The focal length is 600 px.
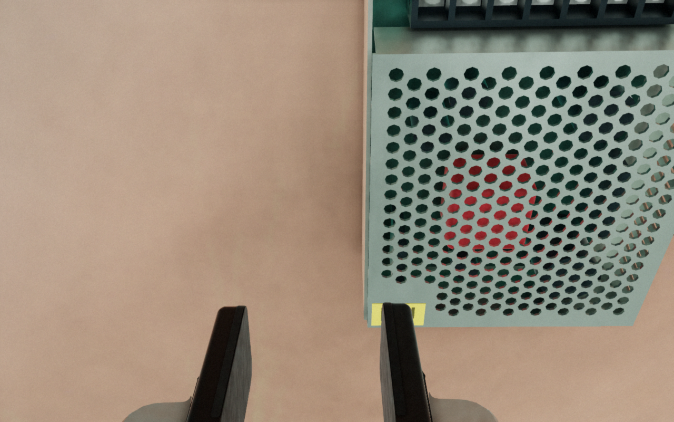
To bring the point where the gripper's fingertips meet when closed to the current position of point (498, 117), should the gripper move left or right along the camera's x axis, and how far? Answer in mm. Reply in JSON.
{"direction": "right", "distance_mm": 51}

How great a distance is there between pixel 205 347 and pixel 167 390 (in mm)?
45

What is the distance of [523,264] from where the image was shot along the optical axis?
24.8cm

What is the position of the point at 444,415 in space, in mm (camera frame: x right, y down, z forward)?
(20, 37, 110)

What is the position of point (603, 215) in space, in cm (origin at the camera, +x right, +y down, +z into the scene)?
(8.5, 0.1, 19.2)

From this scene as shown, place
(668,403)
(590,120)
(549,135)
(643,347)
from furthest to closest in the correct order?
(668,403), (643,347), (549,135), (590,120)

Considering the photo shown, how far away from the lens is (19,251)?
0.259m

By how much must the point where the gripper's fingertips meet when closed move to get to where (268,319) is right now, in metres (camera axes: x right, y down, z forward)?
(-0.027, 0.022, 0.143)

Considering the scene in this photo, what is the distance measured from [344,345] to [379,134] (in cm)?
15.2

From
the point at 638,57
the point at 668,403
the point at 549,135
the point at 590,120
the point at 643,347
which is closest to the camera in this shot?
the point at 638,57

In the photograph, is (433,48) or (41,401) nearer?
(433,48)

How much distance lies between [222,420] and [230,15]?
130 mm

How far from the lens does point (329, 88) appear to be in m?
0.208

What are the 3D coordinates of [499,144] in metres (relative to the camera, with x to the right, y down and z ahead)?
(0.057, -0.023, 0.211)

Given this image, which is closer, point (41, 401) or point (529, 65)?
point (529, 65)

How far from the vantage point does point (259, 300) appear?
0.911ft

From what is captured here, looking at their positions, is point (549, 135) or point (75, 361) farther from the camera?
point (75, 361)

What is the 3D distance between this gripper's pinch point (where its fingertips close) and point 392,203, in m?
0.061

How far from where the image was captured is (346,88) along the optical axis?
0.208m

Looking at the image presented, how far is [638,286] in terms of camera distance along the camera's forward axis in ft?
0.696

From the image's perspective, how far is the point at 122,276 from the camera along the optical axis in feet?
0.879

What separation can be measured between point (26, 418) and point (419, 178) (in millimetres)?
273

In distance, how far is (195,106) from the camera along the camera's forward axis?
213 millimetres

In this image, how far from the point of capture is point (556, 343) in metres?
0.293

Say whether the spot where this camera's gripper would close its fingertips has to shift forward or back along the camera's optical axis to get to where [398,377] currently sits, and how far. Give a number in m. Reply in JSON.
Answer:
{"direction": "back", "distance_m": 0.029}

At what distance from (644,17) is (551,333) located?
0.548 feet

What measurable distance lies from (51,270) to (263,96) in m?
0.133
